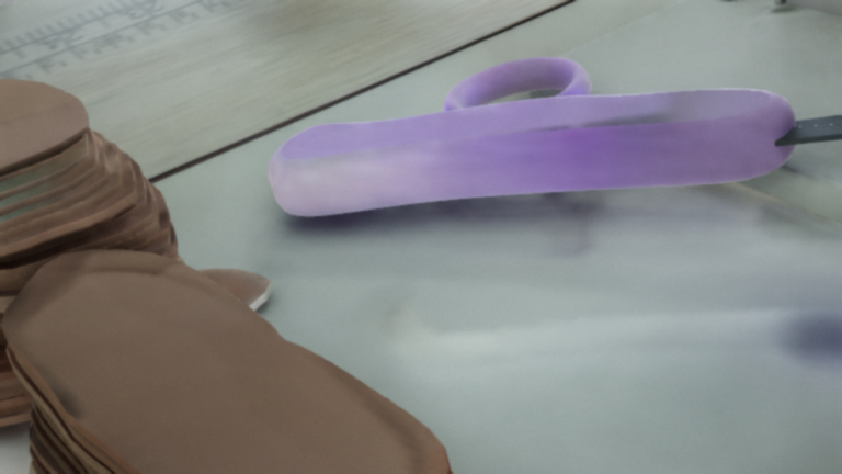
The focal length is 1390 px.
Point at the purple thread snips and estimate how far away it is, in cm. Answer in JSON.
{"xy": [615, 153], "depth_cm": 26.0}
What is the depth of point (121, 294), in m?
0.204
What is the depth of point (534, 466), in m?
0.212
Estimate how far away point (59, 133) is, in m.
0.229
